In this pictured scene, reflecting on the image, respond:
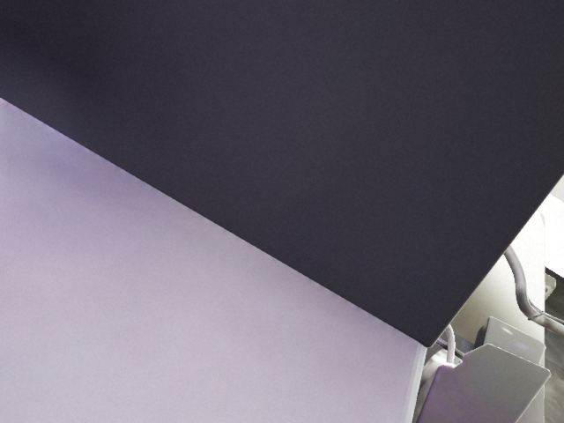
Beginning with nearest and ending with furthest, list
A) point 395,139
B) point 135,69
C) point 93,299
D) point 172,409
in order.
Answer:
point 172,409, point 93,299, point 395,139, point 135,69

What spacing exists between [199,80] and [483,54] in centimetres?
13.4

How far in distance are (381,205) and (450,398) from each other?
217 mm

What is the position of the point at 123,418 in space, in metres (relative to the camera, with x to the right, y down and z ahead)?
(-0.057, 0.074, 0.222)

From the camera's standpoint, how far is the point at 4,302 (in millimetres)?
242

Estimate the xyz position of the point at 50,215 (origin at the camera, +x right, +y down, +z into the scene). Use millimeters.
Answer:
(-109, 2, 292)

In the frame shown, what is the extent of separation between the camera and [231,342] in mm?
273

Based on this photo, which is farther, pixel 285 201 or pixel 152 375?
pixel 285 201

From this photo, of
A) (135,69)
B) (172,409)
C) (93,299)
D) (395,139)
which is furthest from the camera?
(135,69)

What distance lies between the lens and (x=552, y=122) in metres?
0.262

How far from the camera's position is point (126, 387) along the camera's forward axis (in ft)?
0.765

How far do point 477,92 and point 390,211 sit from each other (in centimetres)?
6.9

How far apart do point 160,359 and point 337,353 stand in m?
0.088

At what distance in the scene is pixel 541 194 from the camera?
275 mm

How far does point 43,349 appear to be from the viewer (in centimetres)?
23.2

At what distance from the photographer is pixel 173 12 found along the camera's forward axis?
0.298 meters

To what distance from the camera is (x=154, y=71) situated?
1.030 feet

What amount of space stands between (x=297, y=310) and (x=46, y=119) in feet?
0.581

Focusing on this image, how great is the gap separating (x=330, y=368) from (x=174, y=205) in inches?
4.81

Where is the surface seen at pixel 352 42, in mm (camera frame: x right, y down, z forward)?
(31, -75, 276)

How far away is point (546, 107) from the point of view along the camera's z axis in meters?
0.260

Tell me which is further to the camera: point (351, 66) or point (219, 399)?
point (351, 66)
